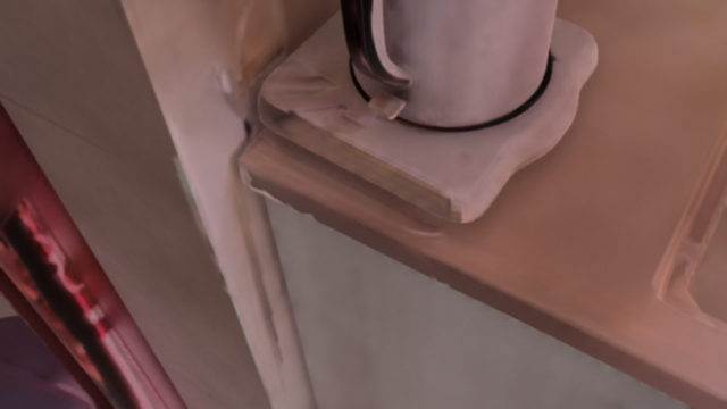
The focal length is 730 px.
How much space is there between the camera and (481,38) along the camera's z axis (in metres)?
0.501

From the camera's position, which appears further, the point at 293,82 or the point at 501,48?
the point at 293,82

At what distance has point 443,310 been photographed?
2.162ft

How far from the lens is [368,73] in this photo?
48.9 centimetres

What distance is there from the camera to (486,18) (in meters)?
0.489

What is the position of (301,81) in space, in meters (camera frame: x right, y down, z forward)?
(-0.052, -0.104, 0.617)

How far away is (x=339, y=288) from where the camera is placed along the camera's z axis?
0.751 m

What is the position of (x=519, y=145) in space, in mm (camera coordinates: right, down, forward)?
(121, -45, 570)

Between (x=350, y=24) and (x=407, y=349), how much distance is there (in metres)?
0.417

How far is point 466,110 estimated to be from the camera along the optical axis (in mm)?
555

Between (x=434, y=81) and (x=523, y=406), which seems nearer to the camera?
(x=434, y=81)

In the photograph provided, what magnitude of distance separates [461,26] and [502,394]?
385 millimetres

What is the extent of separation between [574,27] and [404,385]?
0.438 m

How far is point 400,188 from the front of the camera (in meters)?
0.566

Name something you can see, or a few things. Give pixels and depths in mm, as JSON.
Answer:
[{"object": "pale flat slab", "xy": [349, 133], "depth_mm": 578}]

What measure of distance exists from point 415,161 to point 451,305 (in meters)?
0.153

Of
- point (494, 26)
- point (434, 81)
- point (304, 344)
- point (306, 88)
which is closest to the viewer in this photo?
point (494, 26)

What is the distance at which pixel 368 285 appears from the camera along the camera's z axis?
0.708 m
